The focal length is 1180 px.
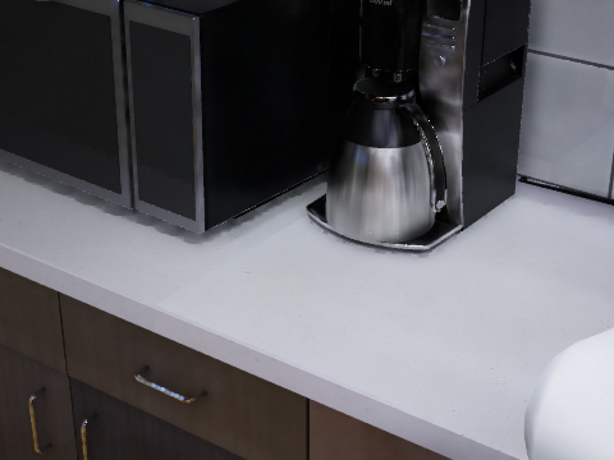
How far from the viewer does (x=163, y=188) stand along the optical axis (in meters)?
1.603

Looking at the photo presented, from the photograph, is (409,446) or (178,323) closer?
(409,446)

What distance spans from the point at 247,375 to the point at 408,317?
0.687 feet

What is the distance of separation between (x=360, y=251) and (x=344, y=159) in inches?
5.03

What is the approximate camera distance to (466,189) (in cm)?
161.7

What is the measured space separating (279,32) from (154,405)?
20.79 inches

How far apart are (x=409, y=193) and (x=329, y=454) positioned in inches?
14.52

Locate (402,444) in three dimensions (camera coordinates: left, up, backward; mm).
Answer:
(-108, -242, -1338)

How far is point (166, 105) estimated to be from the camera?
1538 mm

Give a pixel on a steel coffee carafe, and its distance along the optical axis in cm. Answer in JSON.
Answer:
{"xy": [392, 175], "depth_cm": 155.6}

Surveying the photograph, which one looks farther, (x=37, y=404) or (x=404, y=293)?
(x=37, y=404)

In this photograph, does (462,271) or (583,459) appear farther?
(462,271)

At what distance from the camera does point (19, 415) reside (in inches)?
71.35

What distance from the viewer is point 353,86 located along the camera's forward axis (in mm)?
1626

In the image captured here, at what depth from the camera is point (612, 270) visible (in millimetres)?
1554

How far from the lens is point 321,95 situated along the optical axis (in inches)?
67.54

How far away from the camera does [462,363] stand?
1357 millimetres

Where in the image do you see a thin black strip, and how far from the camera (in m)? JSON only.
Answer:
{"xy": [573, 192], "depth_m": 1.757}

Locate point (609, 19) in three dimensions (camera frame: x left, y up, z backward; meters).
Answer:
(-0.421, 0.293, -1.636)
